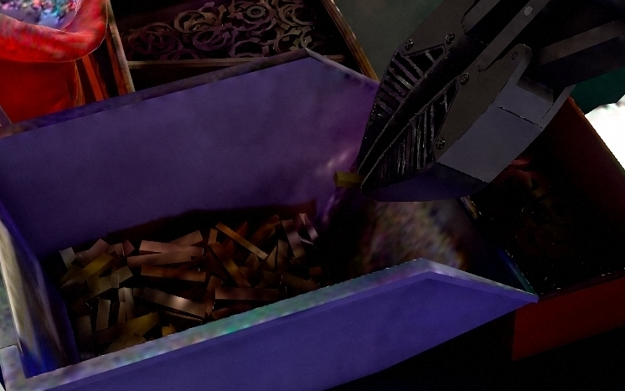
camera-nearest of point [444, 124] and point [19, 50] = point [444, 124]
camera depth of point [463, 75] = 14.3 inches
distance between point [463, 75] and point [488, 239] = 3.4 inches
